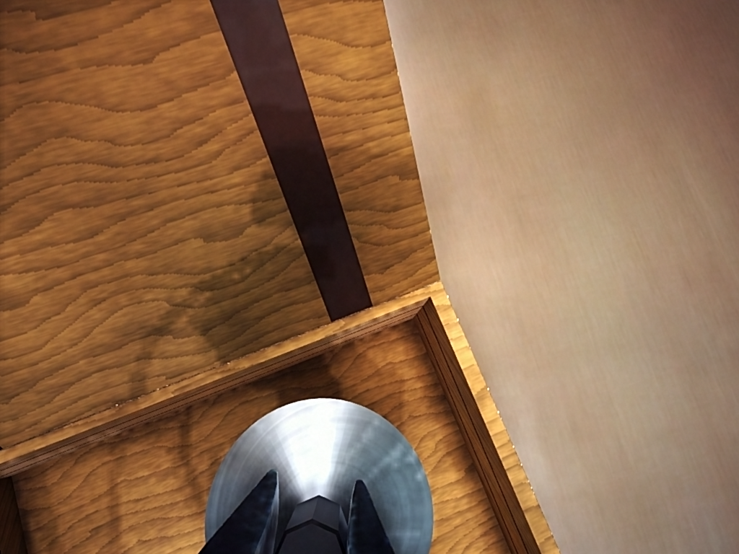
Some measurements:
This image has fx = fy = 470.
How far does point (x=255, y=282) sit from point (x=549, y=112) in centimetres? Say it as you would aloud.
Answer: Twenty centimetres
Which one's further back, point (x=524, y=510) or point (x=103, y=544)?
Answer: Point (x=103, y=544)
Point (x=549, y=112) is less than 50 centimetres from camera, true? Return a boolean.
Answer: True
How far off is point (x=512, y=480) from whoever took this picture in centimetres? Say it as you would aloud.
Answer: Sixteen centimetres
